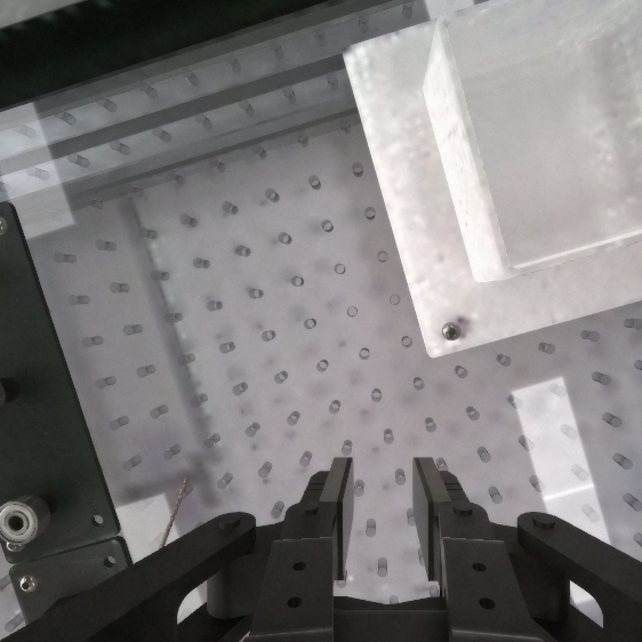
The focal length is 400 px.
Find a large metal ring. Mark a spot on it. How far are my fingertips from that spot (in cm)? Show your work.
Where the fingertips would meet: at (383, 493), depth ≈ 14.0 cm
Large metal ring: at (9, 518), depth ≈ 21.1 cm
Forward = object depth - fingertip depth = 21.1 - 14.0 = 7.1 cm
Right of the fingertips ≈ -19.5 cm
Down from the fingertips ≈ 4.5 cm
Straight-line distance = sqrt(forward^2 + right^2 + down^2) = sqrt(7.1^2 + (-19.5)^2 + 4.5^2) = 21.2 cm
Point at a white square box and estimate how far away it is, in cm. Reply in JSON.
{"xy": [548, 167], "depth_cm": 21.0}
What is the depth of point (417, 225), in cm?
21.5
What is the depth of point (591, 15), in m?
0.183
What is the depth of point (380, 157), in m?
0.213
